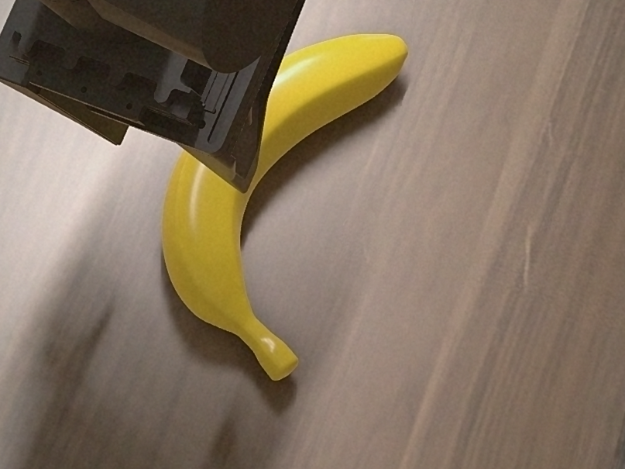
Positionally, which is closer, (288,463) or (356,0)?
(288,463)

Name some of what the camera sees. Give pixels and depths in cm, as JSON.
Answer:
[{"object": "yellow banana", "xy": [340, 84], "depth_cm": 87.0}]

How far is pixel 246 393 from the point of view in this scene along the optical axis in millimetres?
840

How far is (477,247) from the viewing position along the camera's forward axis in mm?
877

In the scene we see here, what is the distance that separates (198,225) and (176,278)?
0.025 metres

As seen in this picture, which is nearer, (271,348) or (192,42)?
(192,42)

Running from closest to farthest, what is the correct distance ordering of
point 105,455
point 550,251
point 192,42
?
point 192,42 → point 105,455 → point 550,251

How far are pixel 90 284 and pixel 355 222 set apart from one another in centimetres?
12.0

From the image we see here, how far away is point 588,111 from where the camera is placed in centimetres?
90.9

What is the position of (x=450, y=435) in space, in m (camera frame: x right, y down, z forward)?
(0.058, 0.085, 0.839)

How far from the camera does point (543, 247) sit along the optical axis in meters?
0.879

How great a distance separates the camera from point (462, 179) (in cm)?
89.0

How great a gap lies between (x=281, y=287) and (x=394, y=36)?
0.127 metres

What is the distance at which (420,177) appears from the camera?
88.9 cm

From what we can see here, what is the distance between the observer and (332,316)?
2.814 feet

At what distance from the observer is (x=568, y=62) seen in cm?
91.9

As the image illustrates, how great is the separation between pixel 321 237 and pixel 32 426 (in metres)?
0.151

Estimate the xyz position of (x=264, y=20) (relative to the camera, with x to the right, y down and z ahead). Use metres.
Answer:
(-0.015, -0.067, 0.622)
